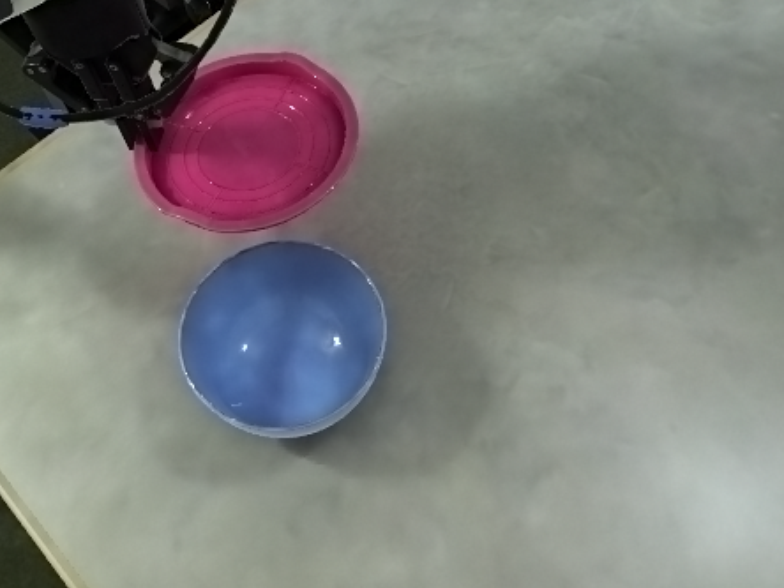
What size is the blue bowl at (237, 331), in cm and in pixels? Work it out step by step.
Real size ≈ 14.8 cm
Edge pixels: (192, 292), (372, 382)
Apparent size = √((372 - 192)² + (382 - 292)²) = 201 px
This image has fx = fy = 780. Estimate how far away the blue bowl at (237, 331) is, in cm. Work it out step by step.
Distance from the camera = focal length · real size / apparent size = 780 · 14.8 / 201 = 57.4 cm
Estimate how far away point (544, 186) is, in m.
0.680
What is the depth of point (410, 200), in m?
0.689
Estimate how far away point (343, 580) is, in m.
0.531
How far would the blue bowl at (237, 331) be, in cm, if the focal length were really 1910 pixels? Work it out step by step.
Distance from the camera = focal length · real size / apparent size = 1910 · 14.8 / 201 = 140.6 cm
